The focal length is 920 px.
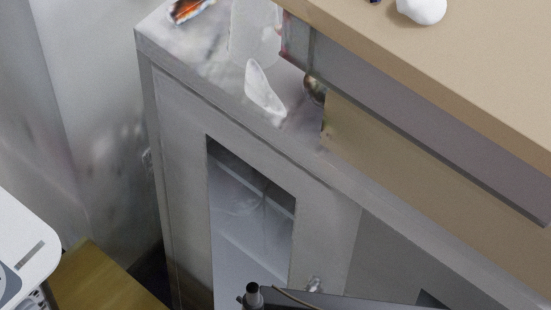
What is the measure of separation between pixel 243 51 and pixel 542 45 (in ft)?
1.51

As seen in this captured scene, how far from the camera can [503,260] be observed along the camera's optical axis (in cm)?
120.2

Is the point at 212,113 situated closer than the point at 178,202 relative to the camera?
Yes

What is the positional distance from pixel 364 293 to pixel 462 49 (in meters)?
0.57

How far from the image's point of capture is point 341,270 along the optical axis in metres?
1.51

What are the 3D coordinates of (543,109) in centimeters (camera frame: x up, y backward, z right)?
(5.1, -102.4, 30.0)

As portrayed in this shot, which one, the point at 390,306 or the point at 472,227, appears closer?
the point at 390,306

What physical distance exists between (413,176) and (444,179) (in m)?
0.06

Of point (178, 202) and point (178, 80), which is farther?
point (178, 202)

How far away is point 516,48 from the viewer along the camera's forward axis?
1.07 metres

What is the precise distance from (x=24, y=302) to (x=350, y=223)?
1.714 ft

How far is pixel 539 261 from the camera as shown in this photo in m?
1.15

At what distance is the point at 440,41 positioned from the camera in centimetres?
107.4

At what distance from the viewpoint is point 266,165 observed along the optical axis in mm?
1438

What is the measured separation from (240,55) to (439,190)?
37.5 cm

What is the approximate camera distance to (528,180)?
3.503 ft

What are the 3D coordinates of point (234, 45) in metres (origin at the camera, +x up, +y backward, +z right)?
(0.163, -1.366, -0.061)

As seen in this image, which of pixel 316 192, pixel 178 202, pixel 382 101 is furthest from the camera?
pixel 178 202

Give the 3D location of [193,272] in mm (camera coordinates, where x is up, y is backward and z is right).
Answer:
(-259, -2024, -181)

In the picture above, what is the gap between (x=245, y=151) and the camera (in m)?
1.45

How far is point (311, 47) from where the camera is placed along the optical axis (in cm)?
117.5

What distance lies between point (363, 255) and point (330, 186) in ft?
0.47

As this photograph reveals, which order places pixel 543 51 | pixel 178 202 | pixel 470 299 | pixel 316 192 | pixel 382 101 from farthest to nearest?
pixel 178 202
pixel 316 192
pixel 470 299
pixel 382 101
pixel 543 51
